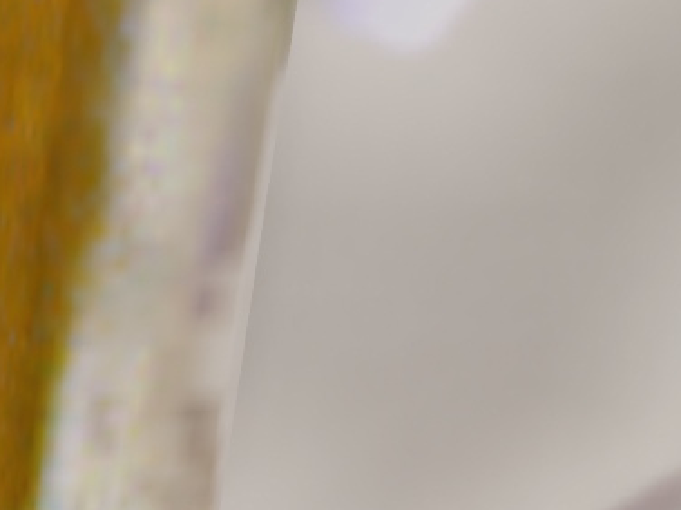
I want to know how far the point at [301, 268] is from the camera. Report lengths in cm.
Close to 20 cm.

I want to know how far the point at [334, 438] is from the camera. Report lengths in cm.
Close to 21 cm.

I want to know how far the point at [292, 295] is from the camera. Report lengths in cm.
Close to 20 cm.

I want to know how far the point at [200, 140] is from the camera. Report lengths in cm.
Close to 15 cm.

I want to know how far the point at [431, 226] is from the camera. Report lengths in cm.
Close to 21 cm.

